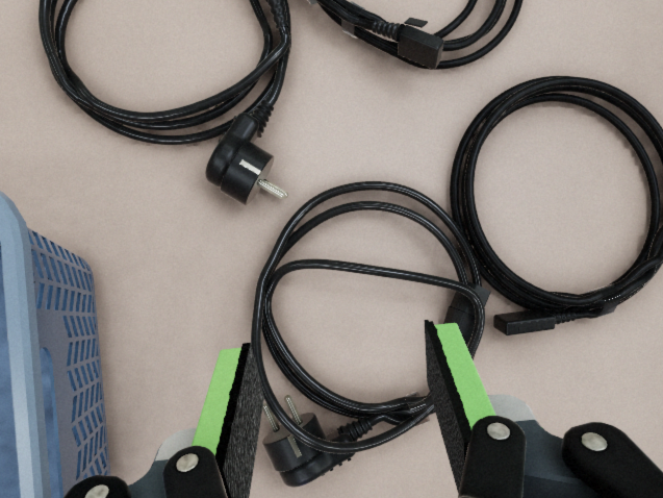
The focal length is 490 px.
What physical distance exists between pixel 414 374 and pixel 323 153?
0.163 m

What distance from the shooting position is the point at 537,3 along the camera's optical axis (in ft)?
1.209

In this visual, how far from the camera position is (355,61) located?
0.348 metres

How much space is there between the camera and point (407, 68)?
1.155 feet

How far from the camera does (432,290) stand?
1.115ft

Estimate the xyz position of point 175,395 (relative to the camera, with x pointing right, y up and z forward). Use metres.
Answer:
(-0.099, -0.093, 0.315)

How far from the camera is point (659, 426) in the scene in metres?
0.350

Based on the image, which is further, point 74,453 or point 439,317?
point 439,317

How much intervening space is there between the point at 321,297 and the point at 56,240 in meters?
0.171

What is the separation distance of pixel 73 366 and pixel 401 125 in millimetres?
251

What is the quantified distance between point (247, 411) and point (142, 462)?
21.3 cm

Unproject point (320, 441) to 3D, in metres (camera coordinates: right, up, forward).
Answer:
(-0.006, -0.109, 0.279)

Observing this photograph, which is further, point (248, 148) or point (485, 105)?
point (485, 105)

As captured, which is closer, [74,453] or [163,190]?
[74,453]

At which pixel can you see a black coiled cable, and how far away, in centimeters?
[306, 443], 27.7 centimeters

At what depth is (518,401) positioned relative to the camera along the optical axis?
0.122m

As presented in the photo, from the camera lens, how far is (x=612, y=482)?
9.3 cm

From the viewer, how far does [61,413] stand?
0.756ft
